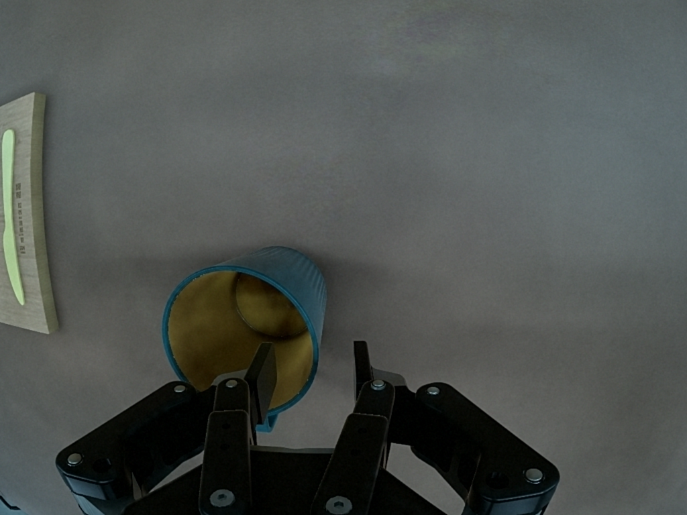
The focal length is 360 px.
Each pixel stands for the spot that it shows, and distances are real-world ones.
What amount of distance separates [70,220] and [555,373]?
44.9 centimetres

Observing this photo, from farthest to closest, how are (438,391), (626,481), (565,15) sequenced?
(626,481) > (565,15) > (438,391)

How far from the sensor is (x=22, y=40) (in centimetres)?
22.4

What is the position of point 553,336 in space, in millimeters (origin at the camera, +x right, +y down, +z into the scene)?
(171, 65, 251)

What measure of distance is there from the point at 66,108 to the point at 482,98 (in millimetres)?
354

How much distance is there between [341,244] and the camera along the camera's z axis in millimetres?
247

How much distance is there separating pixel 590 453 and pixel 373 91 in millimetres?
403

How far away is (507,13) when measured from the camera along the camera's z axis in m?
0.206

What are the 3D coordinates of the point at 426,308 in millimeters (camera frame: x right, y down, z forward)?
(60, 37, 252)

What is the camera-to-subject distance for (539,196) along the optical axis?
0.231m

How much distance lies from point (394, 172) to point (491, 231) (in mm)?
81

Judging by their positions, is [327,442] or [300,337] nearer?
[300,337]

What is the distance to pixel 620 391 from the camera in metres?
0.258

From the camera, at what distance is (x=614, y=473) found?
278 mm

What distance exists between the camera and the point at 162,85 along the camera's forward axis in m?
0.231

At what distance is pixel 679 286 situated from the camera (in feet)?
0.770

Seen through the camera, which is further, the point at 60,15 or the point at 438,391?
the point at 60,15
